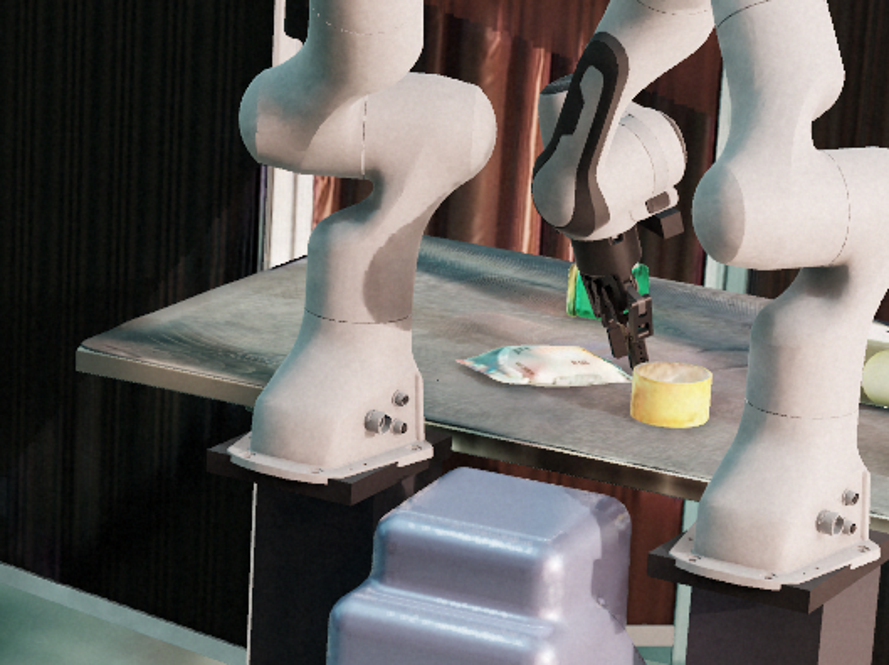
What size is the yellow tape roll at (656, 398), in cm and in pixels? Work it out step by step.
Physical size ~ 8.6 cm
Edge pixels: (631, 391), (710, 397)
Size in pixels = sqrt((710 - 631)**2 + (397 - 391)**2) = 79 px
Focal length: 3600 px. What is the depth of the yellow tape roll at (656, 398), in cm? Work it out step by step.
Distance = focal length * physical size / size in pixels = 3600 * 8.6 / 79 = 391.9 cm
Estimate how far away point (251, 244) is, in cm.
480.0
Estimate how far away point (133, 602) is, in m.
5.056
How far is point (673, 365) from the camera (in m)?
3.957
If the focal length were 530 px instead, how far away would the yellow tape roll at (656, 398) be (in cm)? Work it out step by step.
Distance = focal length * physical size / size in pixels = 530 * 8.6 / 79 = 57.7 cm
